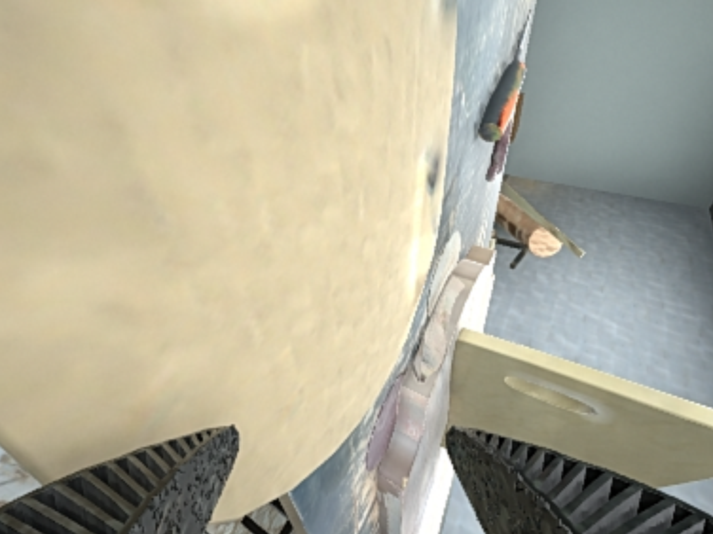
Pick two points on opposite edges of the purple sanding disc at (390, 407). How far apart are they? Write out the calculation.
Actual span ~ 12.6 cm
Edges: (369, 471), (404, 367)
Apparent span = sqrt((404 - 369)**2 + (471 - 367)**2) = 110 px
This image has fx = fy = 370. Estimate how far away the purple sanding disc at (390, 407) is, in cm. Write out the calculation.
Depth = focal length * actual span / apparent span = 370 * 12.6 / 110 = 42.4 cm
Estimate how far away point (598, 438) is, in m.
0.450
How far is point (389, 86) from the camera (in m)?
0.182
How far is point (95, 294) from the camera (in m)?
0.086
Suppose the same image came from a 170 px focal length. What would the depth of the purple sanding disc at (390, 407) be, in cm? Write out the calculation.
Depth = focal length * actual span / apparent span = 170 * 12.6 / 110 = 19.5 cm
